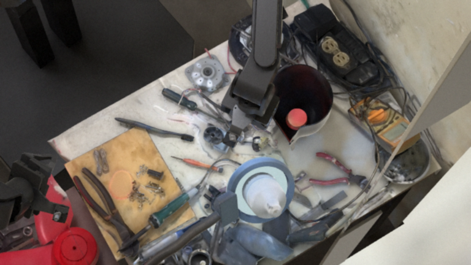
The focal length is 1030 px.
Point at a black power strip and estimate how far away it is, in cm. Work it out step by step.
Pixel: (336, 56)
Opposite edges: (304, 11), (362, 95)
Span in the image = √((362 - 304)² + (95 - 11)²) = 102 px
Physical span ≈ 22.9 cm
Depth = focal length × physical span / span in the image = 1030 × 22.9 / 102 = 231.2 cm
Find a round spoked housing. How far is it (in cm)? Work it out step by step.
Pixel: (213, 139)
Opposite edges: (213, 146), (222, 128)
Span in the image = √((222 - 213)² + (146 - 128)²) = 20 px
Physical span ≈ 4.4 cm
Depth = focal length × physical span / span in the image = 1030 × 4.4 / 20 = 226.6 cm
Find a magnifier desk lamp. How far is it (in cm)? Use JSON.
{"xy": [273, 183], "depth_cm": 195.8}
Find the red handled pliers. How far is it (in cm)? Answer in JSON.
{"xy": [362, 184], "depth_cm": 226.4}
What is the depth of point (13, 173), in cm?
194.9
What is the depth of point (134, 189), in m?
2.234
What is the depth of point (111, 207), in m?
2.212
